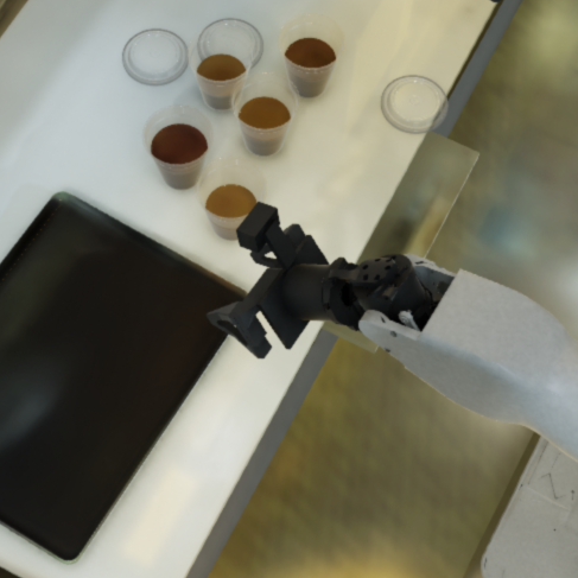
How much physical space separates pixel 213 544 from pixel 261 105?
32.18 inches

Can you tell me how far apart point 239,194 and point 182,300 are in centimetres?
15.8

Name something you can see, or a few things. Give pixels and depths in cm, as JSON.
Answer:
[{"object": "black tray", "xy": [78, 312], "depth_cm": 146.1}, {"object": "clear plastic lid", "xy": [404, 108], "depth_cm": 159.5}]

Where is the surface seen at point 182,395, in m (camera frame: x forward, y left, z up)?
(1.419, 0.133, -0.133)

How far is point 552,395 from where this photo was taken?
1020 mm

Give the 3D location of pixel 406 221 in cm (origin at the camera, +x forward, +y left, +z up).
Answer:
(167.0, -17.1, 9.8)

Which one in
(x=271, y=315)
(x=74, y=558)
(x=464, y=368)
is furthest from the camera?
(x=74, y=558)

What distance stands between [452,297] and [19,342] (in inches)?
24.68

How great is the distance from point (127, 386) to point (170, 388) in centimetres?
5.3

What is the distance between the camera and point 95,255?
1496 millimetres

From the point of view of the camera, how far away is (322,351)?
7.131ft

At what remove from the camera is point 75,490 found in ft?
4.479

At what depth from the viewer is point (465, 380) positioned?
104.8cm

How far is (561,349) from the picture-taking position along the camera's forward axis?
1037mm

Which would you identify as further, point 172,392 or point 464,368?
point 172,392

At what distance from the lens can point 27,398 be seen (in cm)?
141.2

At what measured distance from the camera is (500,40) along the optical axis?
2.630 metres

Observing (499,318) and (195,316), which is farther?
(195,316)
